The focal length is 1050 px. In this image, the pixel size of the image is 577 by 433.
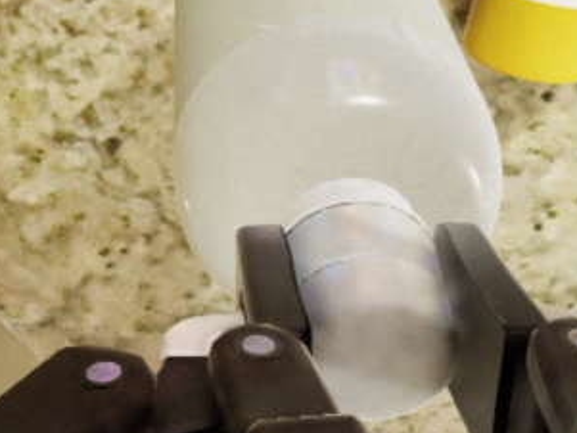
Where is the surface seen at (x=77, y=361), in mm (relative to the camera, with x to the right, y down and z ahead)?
(-24, 17, 120)

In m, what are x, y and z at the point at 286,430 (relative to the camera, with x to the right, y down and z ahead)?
(0.000, 0.020, 0.100)

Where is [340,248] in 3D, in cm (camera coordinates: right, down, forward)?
(0.7, 0.5, 15.7)

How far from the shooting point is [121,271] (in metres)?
0.417

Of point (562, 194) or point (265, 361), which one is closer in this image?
point (265, 361)

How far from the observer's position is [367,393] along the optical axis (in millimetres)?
159

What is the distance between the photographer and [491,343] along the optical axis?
0.142m

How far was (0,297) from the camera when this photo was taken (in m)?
0.421

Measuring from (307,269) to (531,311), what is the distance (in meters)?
0.033

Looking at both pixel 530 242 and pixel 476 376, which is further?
pixel 530 242

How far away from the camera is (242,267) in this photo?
153 millimetres

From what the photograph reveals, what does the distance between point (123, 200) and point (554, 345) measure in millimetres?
285

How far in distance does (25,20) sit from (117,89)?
1.60 inches

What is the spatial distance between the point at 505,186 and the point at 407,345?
0.859 ft

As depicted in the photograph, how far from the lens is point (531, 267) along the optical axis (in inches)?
16.96

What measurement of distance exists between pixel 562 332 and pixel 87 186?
0.283m

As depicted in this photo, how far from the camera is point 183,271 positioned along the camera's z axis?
41.9 cm

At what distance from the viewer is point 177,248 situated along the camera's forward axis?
1.351 ft

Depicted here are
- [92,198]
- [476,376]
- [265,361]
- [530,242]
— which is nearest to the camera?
[265,361]

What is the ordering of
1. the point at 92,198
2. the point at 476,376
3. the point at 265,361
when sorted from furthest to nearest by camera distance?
the point at 92,198, the point at 476,376, the point at 265,361

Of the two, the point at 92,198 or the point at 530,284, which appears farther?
the point at 530,284

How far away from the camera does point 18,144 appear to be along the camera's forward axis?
1.237ft

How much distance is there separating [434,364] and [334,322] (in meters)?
0.017
